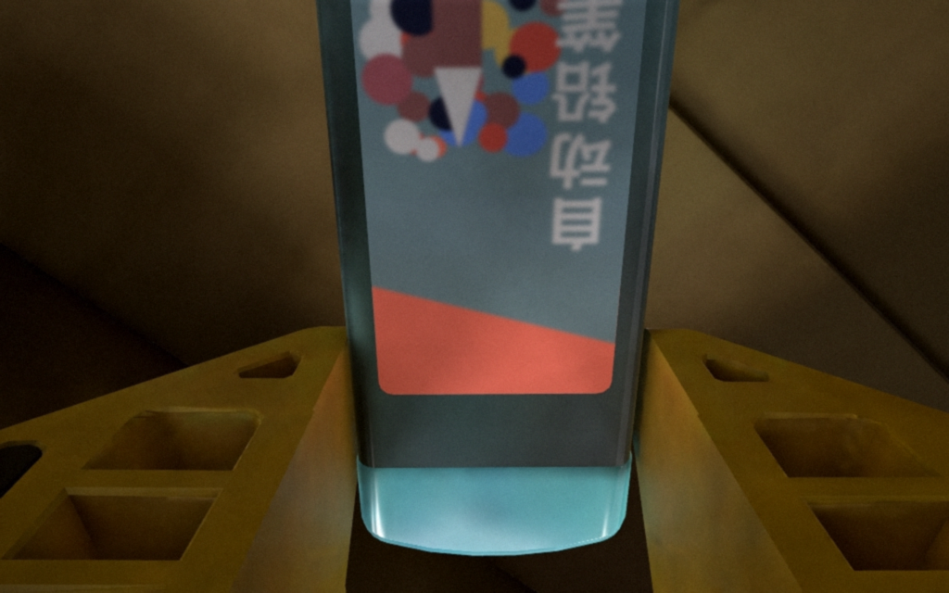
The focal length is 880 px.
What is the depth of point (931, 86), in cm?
18.7
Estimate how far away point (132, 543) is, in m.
0.067
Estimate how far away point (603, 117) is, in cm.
7.7
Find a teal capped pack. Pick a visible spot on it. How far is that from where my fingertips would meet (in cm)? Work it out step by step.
Where the fingertips would meet: pixel (494, 361), depth ≈ 9.8 cm
Teal capped pack: pixel (529, 187), depth ≈ 8.0 cm
Ahead = object depth - fingertip depth = 8.0 - 9.8 = -1.8 cm
Right of the fingertips ≈ 0.3 cm
Down from the fingertips ≈ -1.7 cm
Total distance = sqrt(ahead^2 + right^2 + down^2) = sqrt((-1.8)^2 + 0.3^2 + (-1.7)^2) = 2.5 cm
